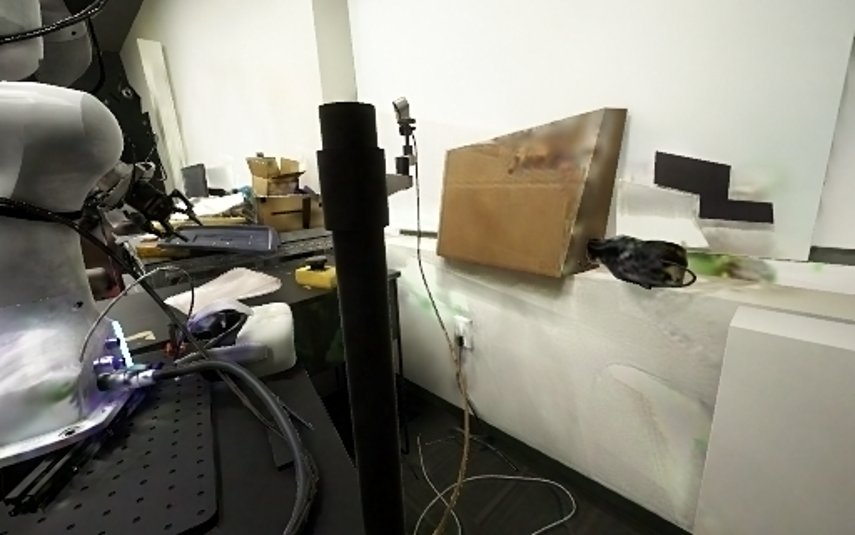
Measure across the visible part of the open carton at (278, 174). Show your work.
True span: about 22.8 cm
Edge pixels: (252, 174), (302, 174)
Span in the image = 302 - 252 = 50 px
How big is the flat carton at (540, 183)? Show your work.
True span: about 57.8 cm
Edge pixels: (444, 167), (612, 196)
Span in the image = sqrt((612 - 444)^2 + (196 - 167)^2) = 170 px
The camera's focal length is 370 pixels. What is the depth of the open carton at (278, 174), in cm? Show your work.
Distance from the camera = focal length * true span / span in the image = 370 * 22.8 / 50 = 168.7 cm
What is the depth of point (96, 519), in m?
0.339
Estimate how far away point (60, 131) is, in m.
0.409
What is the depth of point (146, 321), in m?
0.896
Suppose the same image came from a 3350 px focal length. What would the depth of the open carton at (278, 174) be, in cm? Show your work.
Distance from the camera = focal length * true span / span in the image = 3350 * 22.8 / 50 = 1527.6 cm
